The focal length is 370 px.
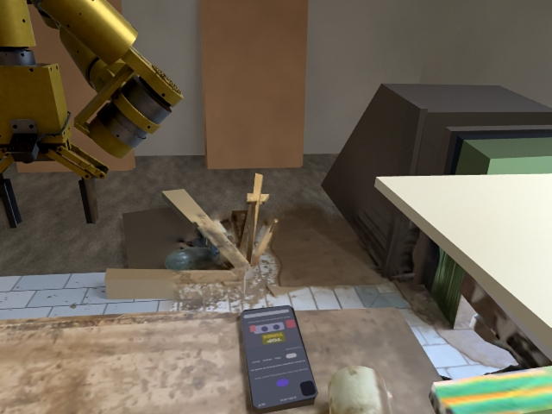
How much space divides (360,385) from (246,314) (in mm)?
214

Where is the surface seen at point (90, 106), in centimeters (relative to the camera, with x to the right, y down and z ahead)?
(-27.9, -15.1, 55.8)

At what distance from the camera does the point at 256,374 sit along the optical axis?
1.517ft

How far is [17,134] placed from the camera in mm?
460

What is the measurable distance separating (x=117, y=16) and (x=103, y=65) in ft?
0.385

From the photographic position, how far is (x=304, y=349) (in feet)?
1.648

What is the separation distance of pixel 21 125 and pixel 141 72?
17.5 cm

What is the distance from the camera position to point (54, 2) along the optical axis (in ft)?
1.496

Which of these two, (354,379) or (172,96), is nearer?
(354,379)

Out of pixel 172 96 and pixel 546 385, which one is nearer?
pixel 546 385

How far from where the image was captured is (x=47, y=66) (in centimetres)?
44.0

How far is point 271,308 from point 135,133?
1.135 ft

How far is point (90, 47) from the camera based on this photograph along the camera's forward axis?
505mm

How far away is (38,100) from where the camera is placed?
0.452m

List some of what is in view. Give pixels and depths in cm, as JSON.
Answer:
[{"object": "dark phone", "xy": [279, 379], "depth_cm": 45.7}]

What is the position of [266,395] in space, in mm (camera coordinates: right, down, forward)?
(-12, 222, 437)

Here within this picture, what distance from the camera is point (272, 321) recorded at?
1.797 feet

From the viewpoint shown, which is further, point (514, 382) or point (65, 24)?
point (65, 24)
